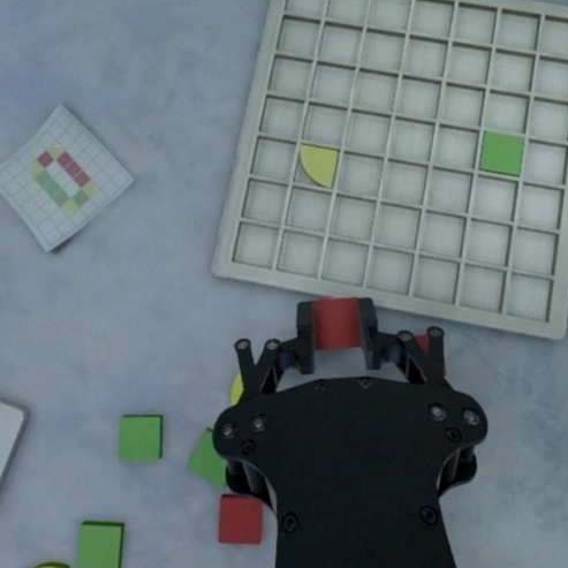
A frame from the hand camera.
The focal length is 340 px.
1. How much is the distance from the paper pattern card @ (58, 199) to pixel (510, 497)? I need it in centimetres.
I get 35 centimeters.
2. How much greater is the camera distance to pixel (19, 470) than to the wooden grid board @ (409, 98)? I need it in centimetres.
4 centimeters more distance.
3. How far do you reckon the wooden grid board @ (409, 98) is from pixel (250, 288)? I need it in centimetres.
It's about 17 centimeters.
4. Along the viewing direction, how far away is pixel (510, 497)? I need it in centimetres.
The depth is 21 centimeters.
